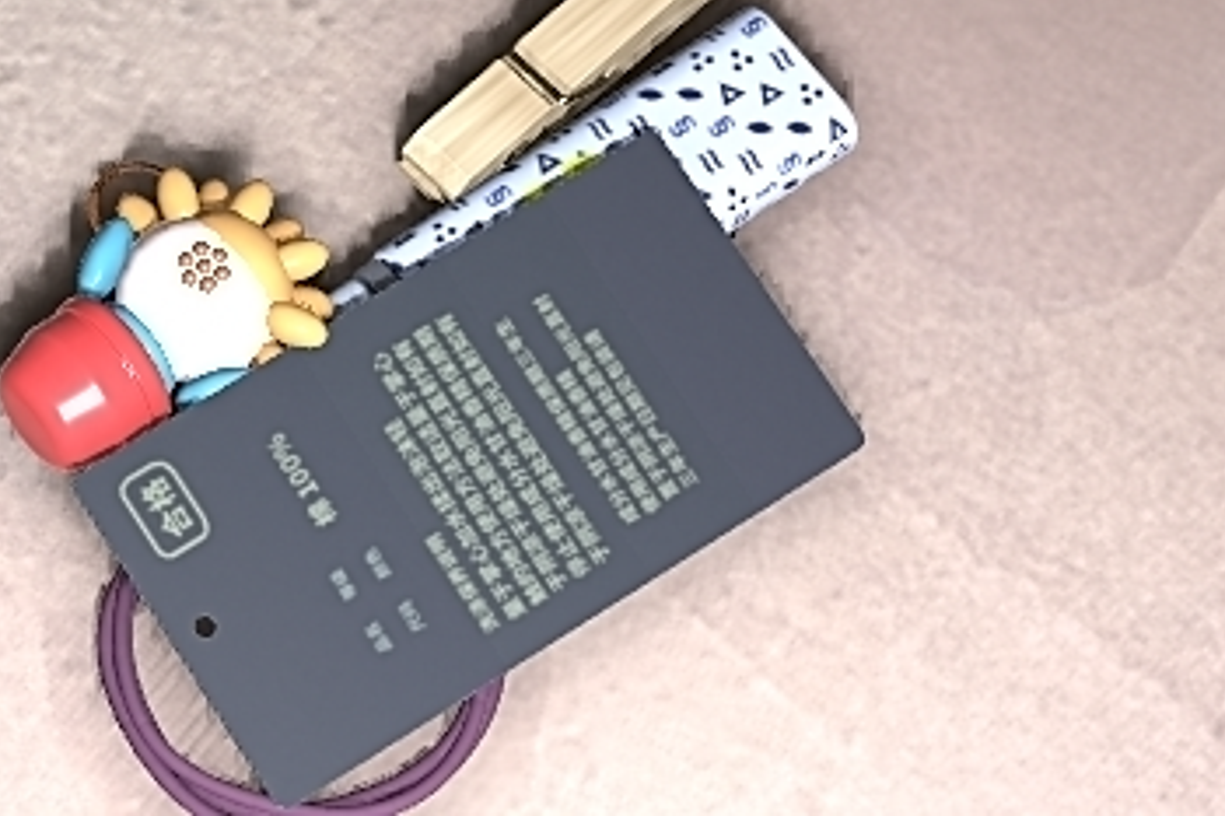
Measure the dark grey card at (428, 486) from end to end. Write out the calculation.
Physical size: about 9.7 cm
Edges: (175, 647), (759, 278)
Size in pixels = sqrt((759 - 175)^2 + (647 - 278)^2) = 691 px
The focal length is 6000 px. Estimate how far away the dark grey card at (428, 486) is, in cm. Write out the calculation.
Distance from the camera = focal length * physical size / size in pixels = 6000 * 9.7 / 691 = 84.2 cm
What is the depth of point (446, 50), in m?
0.852
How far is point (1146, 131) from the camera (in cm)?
84.9
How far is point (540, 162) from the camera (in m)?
0.829
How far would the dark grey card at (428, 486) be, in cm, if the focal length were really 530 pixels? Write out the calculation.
Distance from the camera = focal length * physical size / size in pixels = 530 * 9.7 / 691 = 7.4 cm
